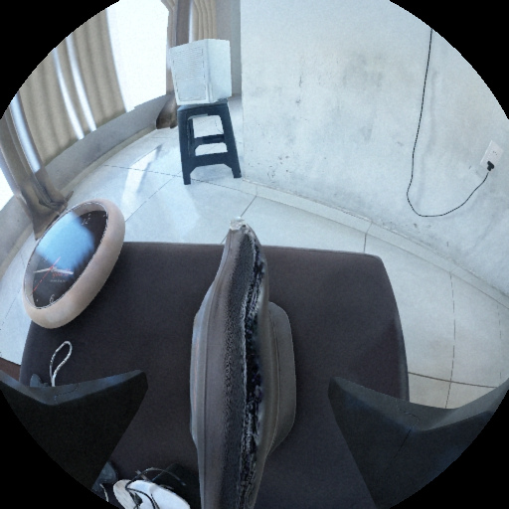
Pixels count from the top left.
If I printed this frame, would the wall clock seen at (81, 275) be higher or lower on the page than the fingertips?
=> higher
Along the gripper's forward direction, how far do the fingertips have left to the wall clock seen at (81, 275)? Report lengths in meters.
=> 0.103 m
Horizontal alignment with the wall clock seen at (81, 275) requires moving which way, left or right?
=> left
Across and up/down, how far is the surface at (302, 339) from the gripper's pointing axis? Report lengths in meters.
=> 0.058 m to the right; 0.018 m down
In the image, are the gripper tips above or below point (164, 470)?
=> above
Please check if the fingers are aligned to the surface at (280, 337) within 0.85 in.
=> no
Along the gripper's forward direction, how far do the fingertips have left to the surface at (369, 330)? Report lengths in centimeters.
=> 11.2 cm
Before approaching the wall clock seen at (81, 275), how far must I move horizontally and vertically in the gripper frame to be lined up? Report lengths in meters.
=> 0.206 m to the left; 0.041 m up
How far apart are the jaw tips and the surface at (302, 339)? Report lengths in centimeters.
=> 12.7 cm
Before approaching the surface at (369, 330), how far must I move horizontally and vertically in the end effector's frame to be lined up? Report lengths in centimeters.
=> 13.7 cm to the right; 1.7 cm down
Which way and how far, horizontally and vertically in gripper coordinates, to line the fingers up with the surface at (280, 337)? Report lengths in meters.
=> 0.034 m to the right; 0.010 m down
